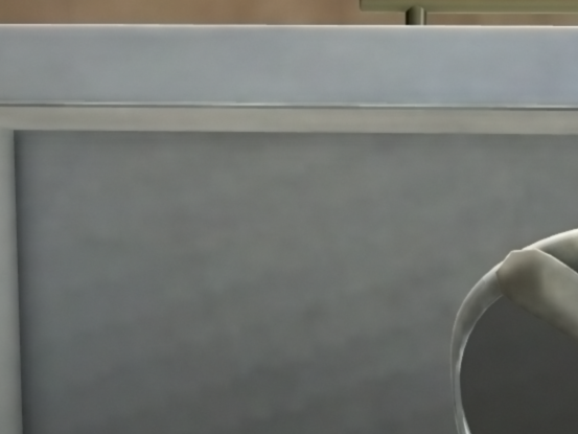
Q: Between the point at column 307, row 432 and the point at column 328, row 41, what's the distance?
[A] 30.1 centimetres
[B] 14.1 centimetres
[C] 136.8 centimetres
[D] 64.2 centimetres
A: [A]
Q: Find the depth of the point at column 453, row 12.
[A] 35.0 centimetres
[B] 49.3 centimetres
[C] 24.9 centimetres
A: [A]
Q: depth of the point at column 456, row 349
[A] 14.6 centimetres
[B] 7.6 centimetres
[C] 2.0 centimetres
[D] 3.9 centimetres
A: [A]
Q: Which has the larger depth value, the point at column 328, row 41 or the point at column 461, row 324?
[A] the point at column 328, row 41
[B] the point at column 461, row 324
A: [A]
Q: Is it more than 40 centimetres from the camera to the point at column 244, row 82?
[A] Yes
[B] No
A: [B]
